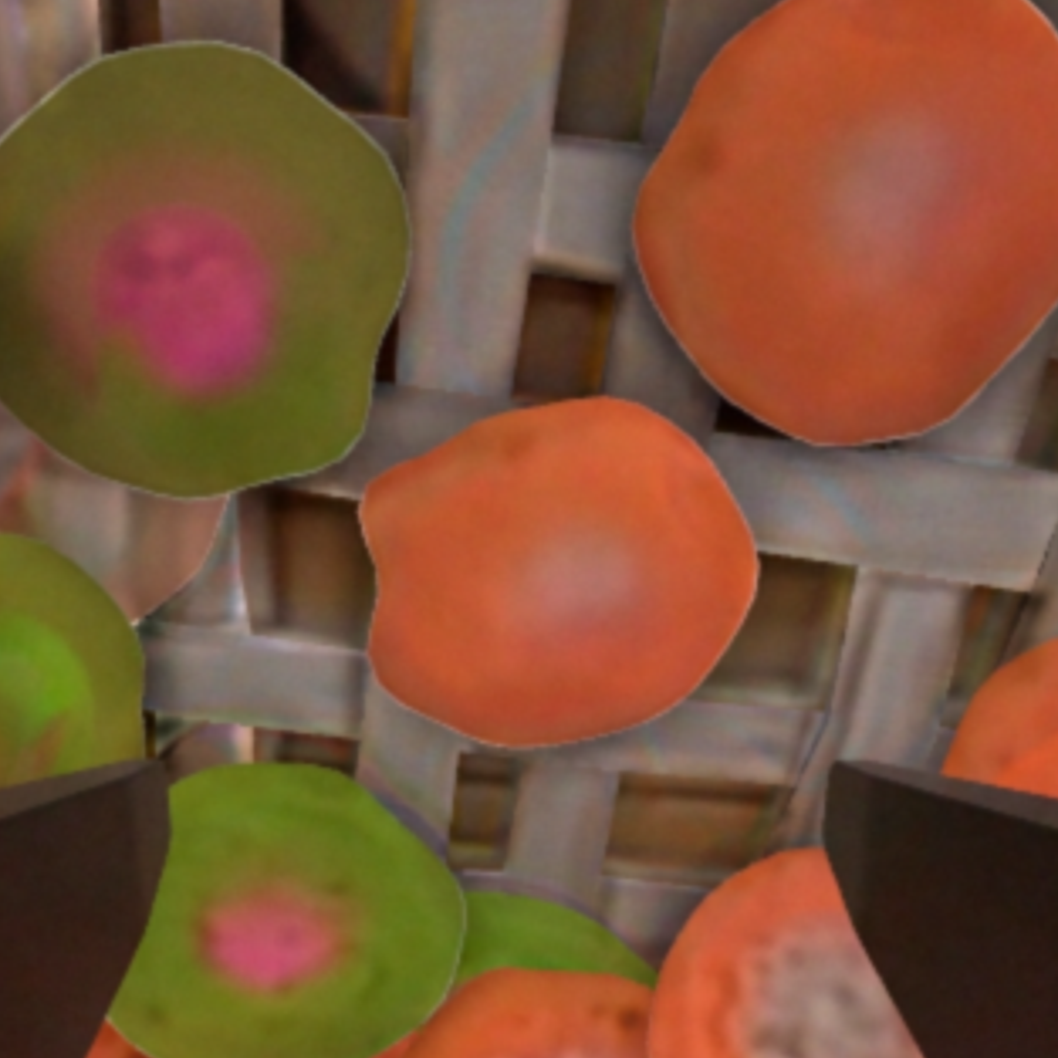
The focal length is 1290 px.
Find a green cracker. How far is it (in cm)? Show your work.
Position in the image: (126, 312)
Edge pixels: (157, 44), (226, 492)
Size in pixels = √((226 − 157)² + (492 − 44)²) = 453 px
Real size ≈ 6.1 cm
Depth = focal length × real size ÷ size in pixels = 1290 × 6.1 ÷ 453 = 17.4 cm
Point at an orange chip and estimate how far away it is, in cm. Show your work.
Position in the image: (599, 508)
Edge pixels: (375, 607), (753, 537)
Size in pixels = √((753 − 375)² + (607 − 537)²) = 384 px
Real size ≈ 6.0 cm
Depth = focal length × real size ÷ size in pixels = 1290 × 6.0 ÷ 384 = 20.2 cm
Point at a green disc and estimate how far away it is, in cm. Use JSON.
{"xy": [265, 883], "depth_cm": 21.7}
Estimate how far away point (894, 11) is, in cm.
16.2
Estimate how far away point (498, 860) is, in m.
0.248
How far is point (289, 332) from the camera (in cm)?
18.1
